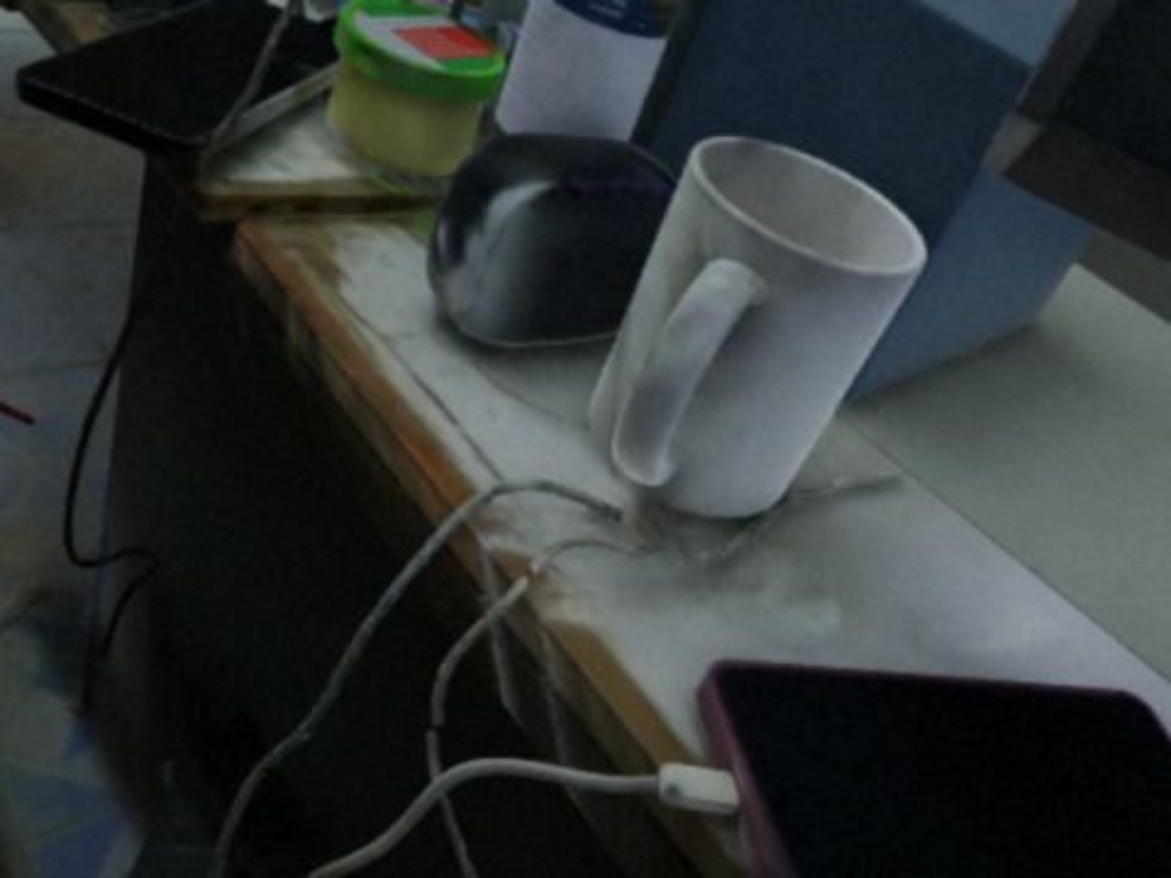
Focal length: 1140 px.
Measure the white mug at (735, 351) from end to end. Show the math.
Actual span ~ 12.8 cm
Edges: (661, 499), (829, 164)
Span in the image = sqrt((829 - 661)**2 + (499 - 164)**2) = 375 px
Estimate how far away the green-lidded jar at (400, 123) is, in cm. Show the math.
Actual span ~ 6.2 cm
Edges: (329, 101), (473, 146)
Span in the image = sqrt((473 - 329)**2 + (146 - 101)**2) = 151 px
Distance = focal length * actual span / span in the image = 1140 * 6.2 / 151 = 46.8 cm
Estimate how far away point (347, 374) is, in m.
0.381
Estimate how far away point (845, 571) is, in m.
0.391
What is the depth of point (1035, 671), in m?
0.384
